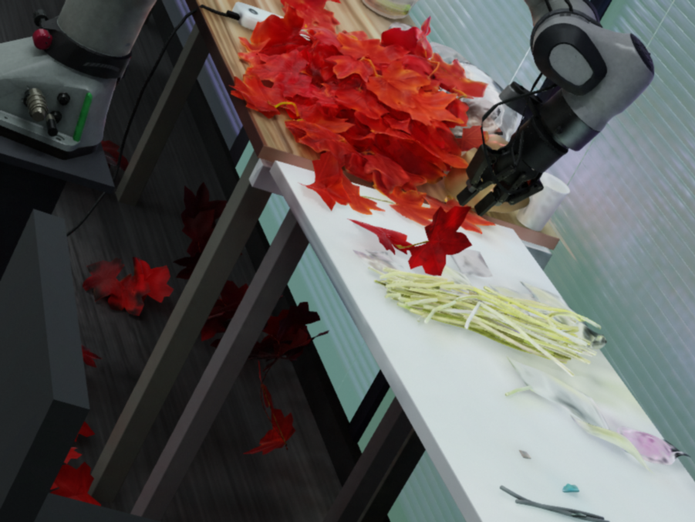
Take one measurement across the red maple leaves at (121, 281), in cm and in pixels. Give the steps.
True size ≈ 17.8 cm
Edges: (91, 274), (169, 294)
Apparent size = sqrt((169 - 91)^2 + (294 - 274)^2) = 81 px
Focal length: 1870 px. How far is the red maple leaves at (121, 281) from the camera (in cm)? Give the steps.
Depth = focal length * true size / apparent size = 1870 * 17.8 / 81 = 410.9 cm
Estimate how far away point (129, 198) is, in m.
4.401
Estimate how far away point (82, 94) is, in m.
2.602
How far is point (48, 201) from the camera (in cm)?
266.7
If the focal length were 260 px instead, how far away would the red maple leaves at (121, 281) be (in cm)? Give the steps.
Depth = focal length * true size / apparent size = 260 * 17.8 / 81 = 57.1 cm
